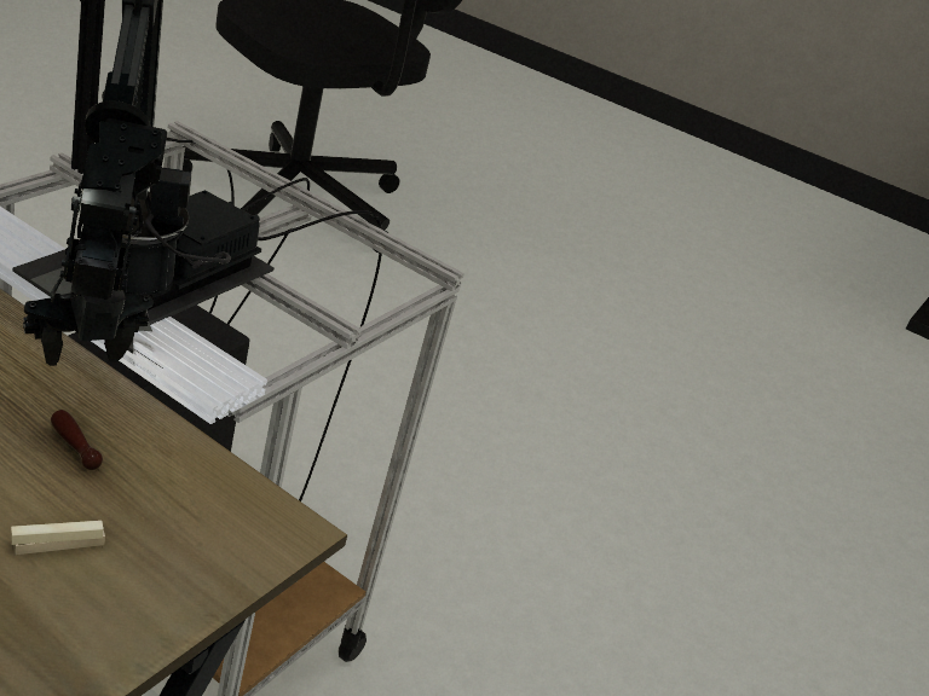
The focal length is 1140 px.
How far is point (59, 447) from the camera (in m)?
0.986
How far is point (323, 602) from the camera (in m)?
1.639
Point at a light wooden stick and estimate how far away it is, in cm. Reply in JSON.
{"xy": [21, 534], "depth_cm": 86.5}
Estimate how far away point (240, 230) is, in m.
1.254
